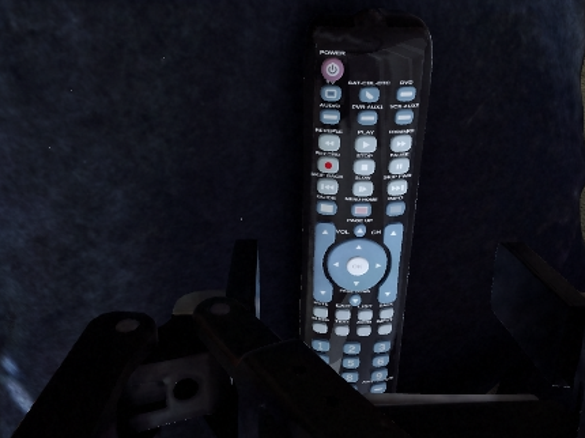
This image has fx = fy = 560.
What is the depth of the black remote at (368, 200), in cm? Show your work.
Actual size: about 4.7 cm
Endpoints: (302, 200), (416, 201)
Size in pixels = sqrt((416 - 302)^2 + (201 - 200)^2) = 114 px
Depth = focal length * actual size / size in pixels = 560 * 4.7 / 114 = 23.1 cm
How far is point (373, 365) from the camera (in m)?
0.258
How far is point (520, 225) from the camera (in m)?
0.293
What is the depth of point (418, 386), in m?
0.322
